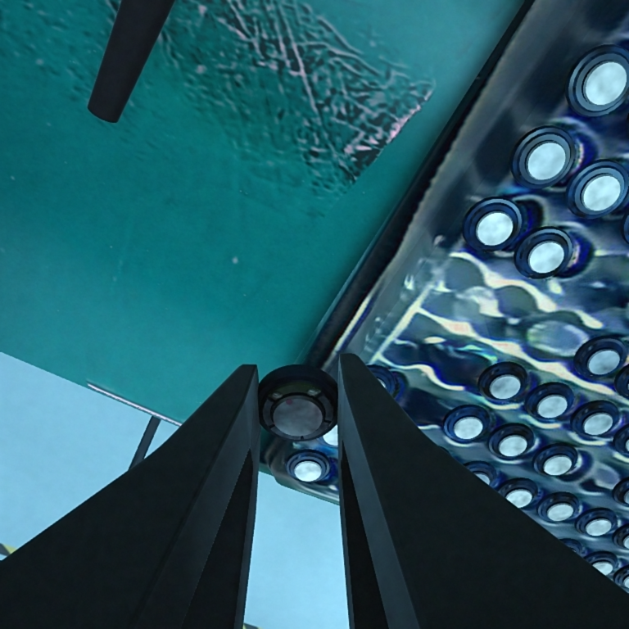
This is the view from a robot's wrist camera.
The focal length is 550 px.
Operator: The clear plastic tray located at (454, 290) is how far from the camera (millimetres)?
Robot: Depth: 159 mm.
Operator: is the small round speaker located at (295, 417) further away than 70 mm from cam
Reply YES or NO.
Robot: YES.
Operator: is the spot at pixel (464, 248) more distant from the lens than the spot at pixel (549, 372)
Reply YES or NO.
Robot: NO.
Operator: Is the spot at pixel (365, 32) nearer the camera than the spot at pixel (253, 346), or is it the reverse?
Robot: The spot at pixel (365, 32).
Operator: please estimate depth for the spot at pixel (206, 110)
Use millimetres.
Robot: It's roughly 145 mm from the lens.
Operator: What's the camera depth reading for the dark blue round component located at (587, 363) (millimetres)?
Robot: I'd say 170 mm.
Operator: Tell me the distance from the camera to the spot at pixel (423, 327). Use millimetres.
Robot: Close to 165 mm.
